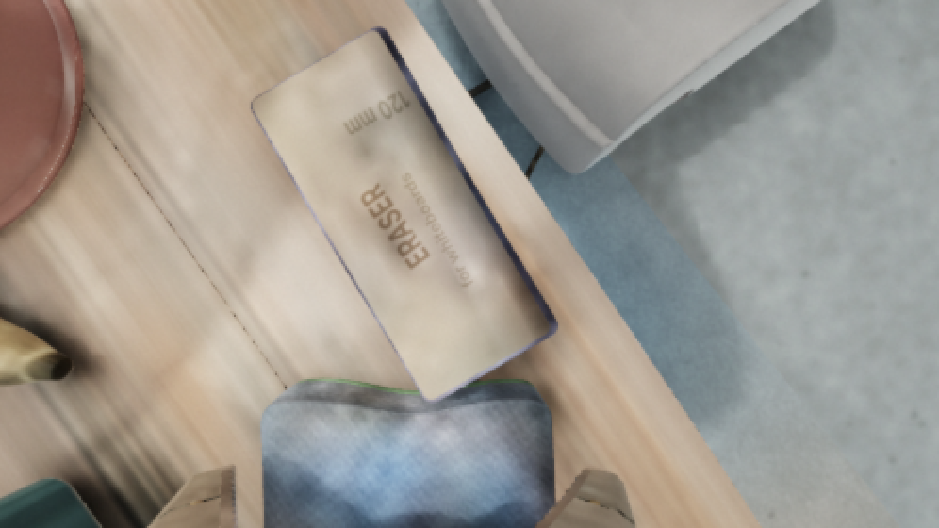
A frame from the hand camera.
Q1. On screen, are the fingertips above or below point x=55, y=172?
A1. Below.

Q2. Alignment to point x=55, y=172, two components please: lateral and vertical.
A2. 16.3 centimetres to the left, then 13.3 centimetres up.

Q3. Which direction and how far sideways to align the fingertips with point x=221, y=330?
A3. 9.1 centimetres to the left.

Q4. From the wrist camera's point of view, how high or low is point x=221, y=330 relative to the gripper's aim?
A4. 6.1 centimetres up.

